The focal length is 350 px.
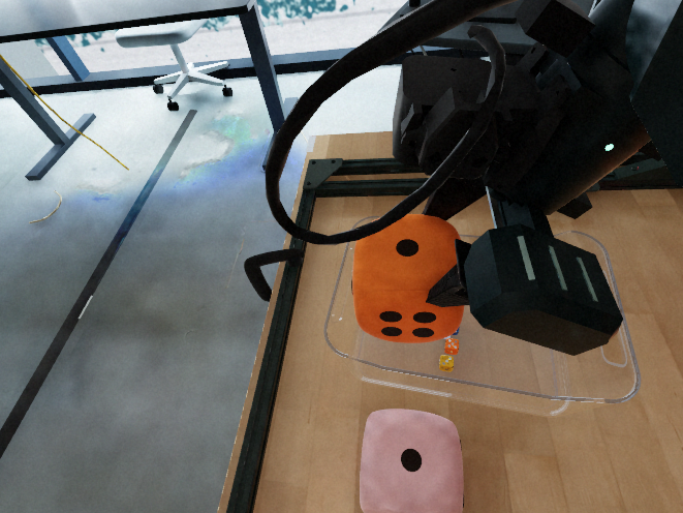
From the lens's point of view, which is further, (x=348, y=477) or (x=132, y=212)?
(x=132, y=212)

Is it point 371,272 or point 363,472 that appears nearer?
point 371,272

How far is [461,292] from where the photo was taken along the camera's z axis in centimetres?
20.7

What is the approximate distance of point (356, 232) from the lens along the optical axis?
5.09 inches

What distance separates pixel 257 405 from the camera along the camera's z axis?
1.234 feet

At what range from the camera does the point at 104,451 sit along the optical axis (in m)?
1.097

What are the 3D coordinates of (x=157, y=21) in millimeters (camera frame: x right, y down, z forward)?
(-700, -892, 1342)

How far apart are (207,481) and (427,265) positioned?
111.0 centimetres

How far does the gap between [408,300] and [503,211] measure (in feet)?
0.268

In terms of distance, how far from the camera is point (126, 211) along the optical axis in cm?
182.6

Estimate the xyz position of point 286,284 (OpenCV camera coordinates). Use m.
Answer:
(-0.075, 0.039, 0.472)

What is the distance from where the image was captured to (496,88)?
0.124 m

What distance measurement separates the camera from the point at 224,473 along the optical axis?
1.019 m

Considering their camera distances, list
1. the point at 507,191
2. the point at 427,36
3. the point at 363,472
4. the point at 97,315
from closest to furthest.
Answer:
the point at 427,36, the point at 507,191, the point at 363,472, the point at 97,315

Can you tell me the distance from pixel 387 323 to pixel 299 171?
5.543ft

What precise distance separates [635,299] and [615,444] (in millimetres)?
178

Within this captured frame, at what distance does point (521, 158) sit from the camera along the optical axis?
0.156 meters
